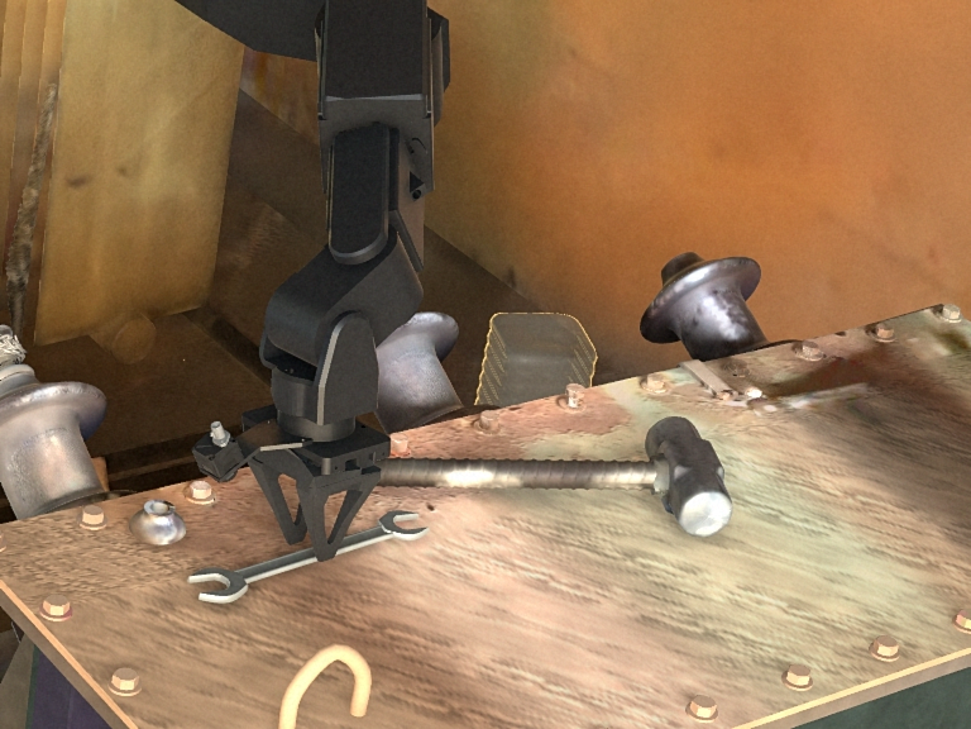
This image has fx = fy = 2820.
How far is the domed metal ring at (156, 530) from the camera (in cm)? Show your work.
Actual size: about 4.1 cm
Edges: (128, 522), (184, 522)
Apparent size = 184 - 128 = 56 px
Depth = focal length * actual size / apparent size = 2820 * 4.1 / 56 = 206.5 cm
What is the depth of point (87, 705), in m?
2.014
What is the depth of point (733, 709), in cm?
204.1
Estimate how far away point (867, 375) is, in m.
2.541
